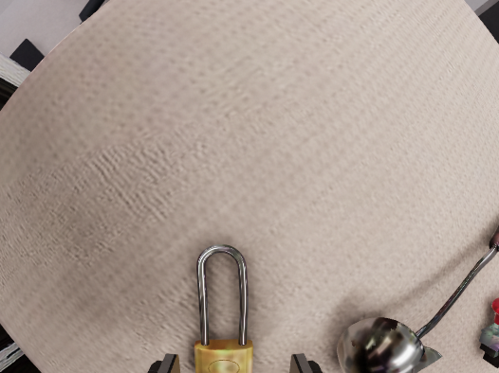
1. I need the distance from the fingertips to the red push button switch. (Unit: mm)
The fingertips are 264 millimetres from the red push button switch.
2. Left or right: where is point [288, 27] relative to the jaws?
Pretty sure it's right.
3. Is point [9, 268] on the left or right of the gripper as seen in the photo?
Left, judging by the image.
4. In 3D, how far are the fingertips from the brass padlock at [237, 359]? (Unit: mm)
17 millimetres away.
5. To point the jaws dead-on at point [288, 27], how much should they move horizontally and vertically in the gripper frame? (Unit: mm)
The sideways and vertical offset from the gripper's axis to point [288, 27] is 40 millimetres right and 226 millimetres up.
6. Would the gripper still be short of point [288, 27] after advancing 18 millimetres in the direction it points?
yes
